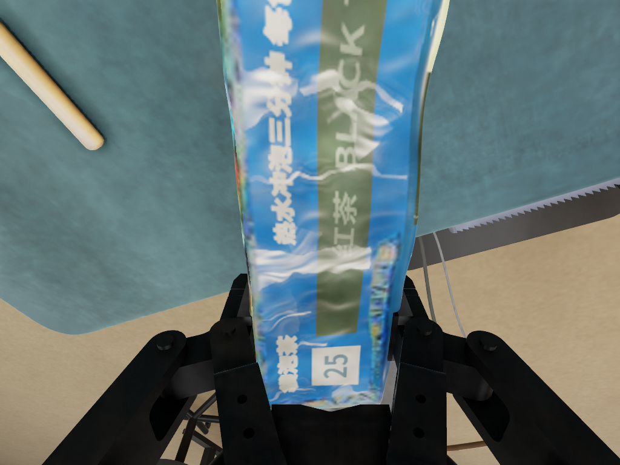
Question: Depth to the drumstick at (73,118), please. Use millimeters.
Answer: 267 mm

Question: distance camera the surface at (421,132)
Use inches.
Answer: 3.8 in

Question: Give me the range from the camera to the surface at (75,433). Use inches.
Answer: 3.3 in

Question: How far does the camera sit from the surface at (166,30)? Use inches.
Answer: 9.2 in

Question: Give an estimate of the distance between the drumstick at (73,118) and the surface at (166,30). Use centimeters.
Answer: 10.3 cm

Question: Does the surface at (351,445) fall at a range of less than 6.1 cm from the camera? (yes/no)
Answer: no

